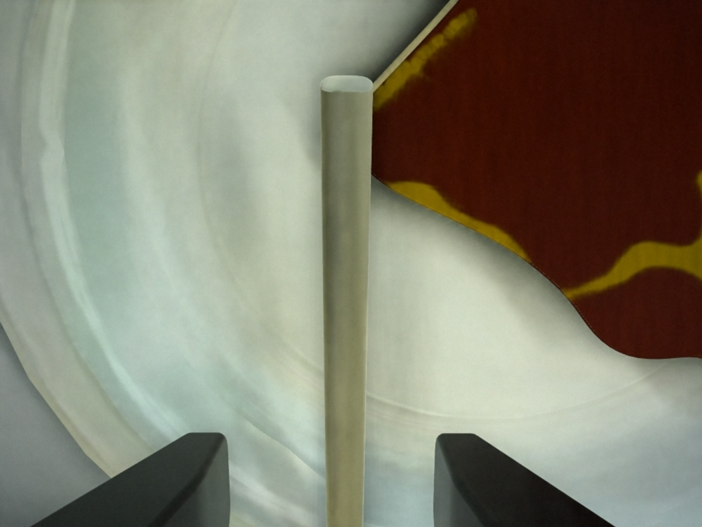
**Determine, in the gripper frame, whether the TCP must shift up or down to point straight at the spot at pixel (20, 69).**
up

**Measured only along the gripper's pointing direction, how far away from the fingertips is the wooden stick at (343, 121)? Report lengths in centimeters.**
1.1 cm

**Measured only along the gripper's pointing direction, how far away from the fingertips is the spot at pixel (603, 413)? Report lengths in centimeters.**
4.9 cm

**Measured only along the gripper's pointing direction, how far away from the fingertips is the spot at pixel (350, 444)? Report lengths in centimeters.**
2.2 cm

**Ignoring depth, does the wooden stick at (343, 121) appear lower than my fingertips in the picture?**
no

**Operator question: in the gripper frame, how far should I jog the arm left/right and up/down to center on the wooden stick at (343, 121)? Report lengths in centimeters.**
right: 0.1 cm, then up: 3.7 cm

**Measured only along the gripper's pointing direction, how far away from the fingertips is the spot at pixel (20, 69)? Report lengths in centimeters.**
2.7 cm

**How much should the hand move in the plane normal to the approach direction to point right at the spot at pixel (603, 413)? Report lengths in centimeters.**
right: 4.5 cm, then down: 1.6 cm

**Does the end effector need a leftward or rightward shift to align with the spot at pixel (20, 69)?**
left

